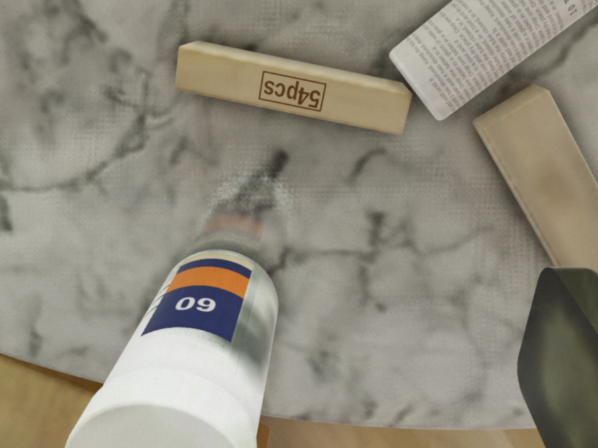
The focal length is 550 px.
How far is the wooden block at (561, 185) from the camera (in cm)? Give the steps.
True span ≈ 2.6 cm
Edges: (522, 208), (589, 170)
Span in pixels = √((589 - 522)² + (208 - 170)²) = 77 px
Depth = focal length · true span / span in pixels = 550 · 2.6 / 77 = 18.6 cm
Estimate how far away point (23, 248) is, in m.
0.227
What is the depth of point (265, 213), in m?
0.217
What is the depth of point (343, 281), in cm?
22.5
